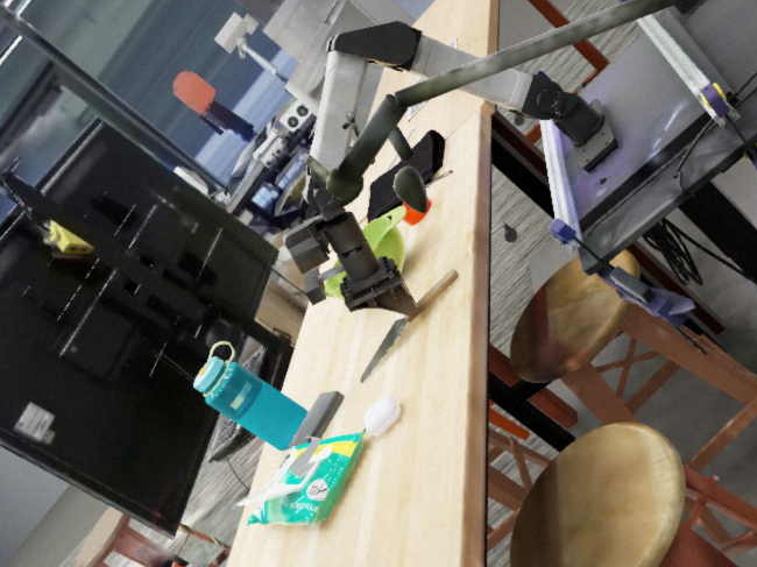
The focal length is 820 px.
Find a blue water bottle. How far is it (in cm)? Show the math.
Pixel: (278, 415)
Opposite edges: (231, 419), (264, 382)
Apparent size = √((264 - 231)² + (419 - 382)²) = 50 px
True size ≈ 9.0 cm
Depth = focal length × true size / apparent size = 820 × 9.0 / 50 = 147.6 cm
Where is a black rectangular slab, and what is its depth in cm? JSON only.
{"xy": [315, 419], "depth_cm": 146.9}
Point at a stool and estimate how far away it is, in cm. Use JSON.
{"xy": [581, 511], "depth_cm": 129.3}
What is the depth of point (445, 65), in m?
1.287
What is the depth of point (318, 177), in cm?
128.1
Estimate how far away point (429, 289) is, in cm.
147.1
